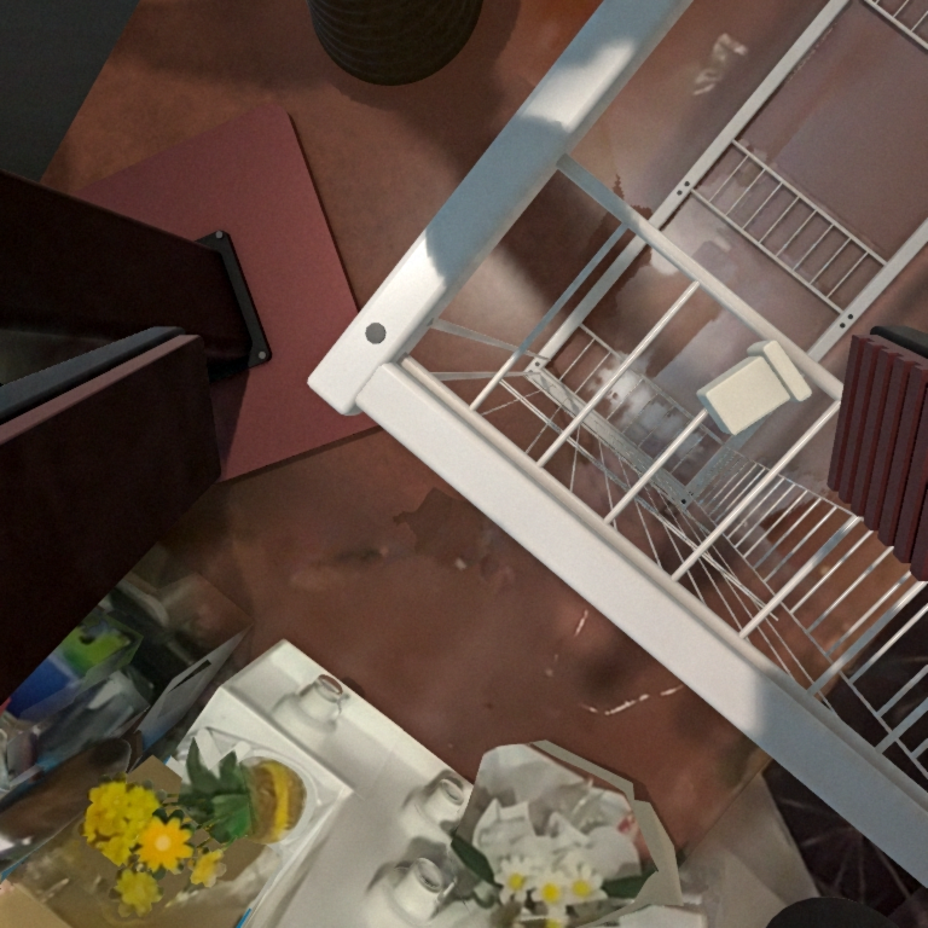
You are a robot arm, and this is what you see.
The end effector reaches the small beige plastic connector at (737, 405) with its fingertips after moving six centimetres to the right, three centimetres down and nine centimetres forward.
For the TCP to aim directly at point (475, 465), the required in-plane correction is one centimetre to the left and five centimetres down.
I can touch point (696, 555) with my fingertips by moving six centimetres to the right, eight centimetres down and ten centimetres forward.
